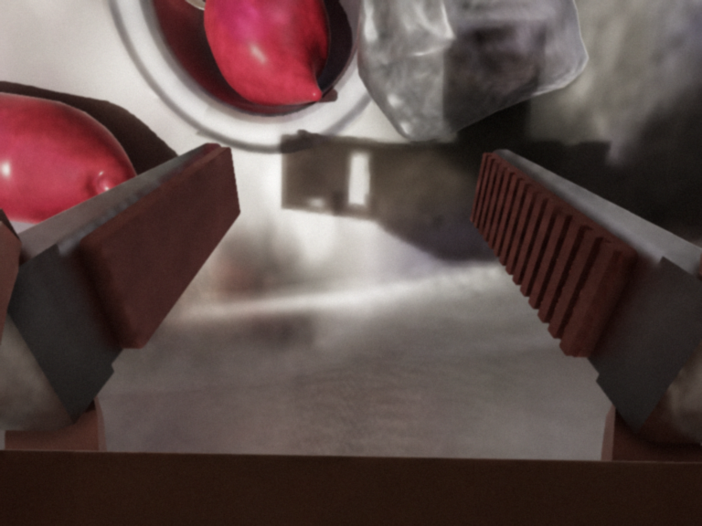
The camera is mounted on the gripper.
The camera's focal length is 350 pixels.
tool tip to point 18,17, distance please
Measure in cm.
approximately 14.3 centimetres
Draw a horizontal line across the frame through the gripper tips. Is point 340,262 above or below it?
below
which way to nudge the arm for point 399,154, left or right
right
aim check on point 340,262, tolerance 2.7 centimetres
nope
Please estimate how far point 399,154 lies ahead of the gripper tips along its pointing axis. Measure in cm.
approximately 4.9 centimetres
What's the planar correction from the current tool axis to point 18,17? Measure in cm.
left: 12.6 centimetres, then up: 4.3 centimetres
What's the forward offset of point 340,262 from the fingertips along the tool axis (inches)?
approximately 1.6 inches
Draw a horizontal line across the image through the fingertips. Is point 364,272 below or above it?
below
